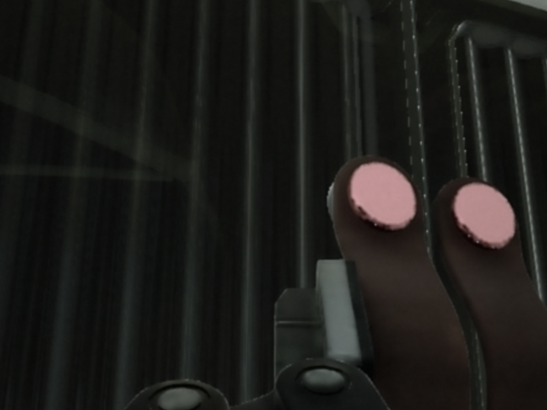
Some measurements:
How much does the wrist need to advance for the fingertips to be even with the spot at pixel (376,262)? 1.6 cm
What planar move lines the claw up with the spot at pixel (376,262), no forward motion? left: 1.4 cm; up: 0.3 cm
